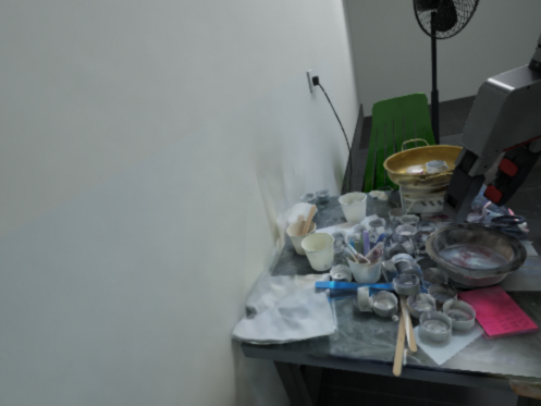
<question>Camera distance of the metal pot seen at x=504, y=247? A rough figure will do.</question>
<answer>Depth: 19 inches.</answer>
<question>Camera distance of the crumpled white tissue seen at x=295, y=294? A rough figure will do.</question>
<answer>Depth: 23 inches.</answer>
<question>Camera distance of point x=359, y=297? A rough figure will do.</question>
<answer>Depth: 19 inches.</answer>
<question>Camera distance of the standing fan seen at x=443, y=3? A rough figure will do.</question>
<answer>Depth: 60 inches.</answer>
